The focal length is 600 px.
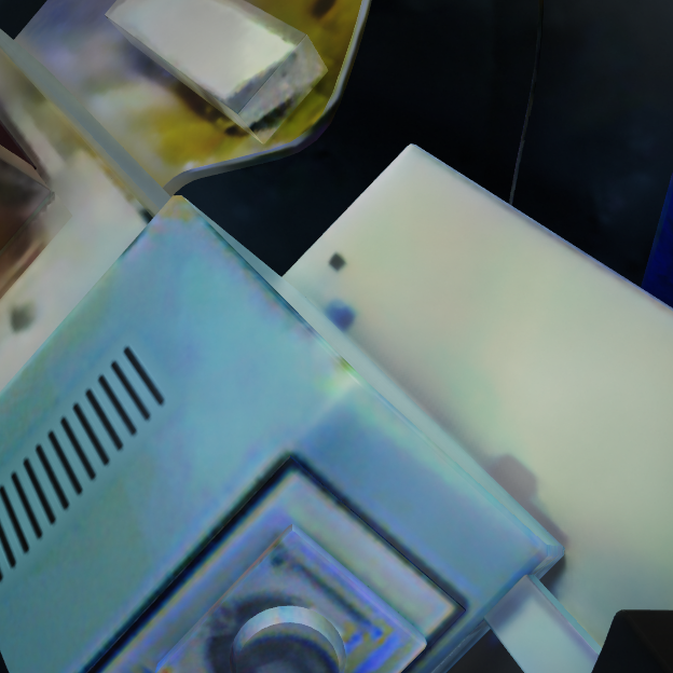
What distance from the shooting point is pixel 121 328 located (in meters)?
0.191

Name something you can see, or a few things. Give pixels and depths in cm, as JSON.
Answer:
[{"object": "white box", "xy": [257, 95], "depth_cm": 43.0}]

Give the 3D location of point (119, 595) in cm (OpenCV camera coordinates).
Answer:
(-5.9, 7.0, 16.0)

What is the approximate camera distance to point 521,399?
0.237 meters

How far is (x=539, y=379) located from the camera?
23.6 cm

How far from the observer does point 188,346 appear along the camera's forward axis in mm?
177

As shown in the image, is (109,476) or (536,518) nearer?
(109,476)

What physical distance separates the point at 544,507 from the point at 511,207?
12.6 cm

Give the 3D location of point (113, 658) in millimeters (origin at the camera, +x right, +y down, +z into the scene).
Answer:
(-59, 85, 156)

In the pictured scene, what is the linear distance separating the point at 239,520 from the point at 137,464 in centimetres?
3.9

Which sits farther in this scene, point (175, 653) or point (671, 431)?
point (671, 431)

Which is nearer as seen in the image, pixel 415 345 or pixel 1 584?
pixel 1 584

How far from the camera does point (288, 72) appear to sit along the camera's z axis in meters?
0.435

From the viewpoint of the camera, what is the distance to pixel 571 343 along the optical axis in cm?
23.6

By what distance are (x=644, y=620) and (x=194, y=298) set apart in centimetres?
15.4

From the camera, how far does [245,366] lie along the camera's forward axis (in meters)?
0.167

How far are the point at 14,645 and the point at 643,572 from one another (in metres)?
0.198

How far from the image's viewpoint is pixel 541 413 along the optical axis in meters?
0.232
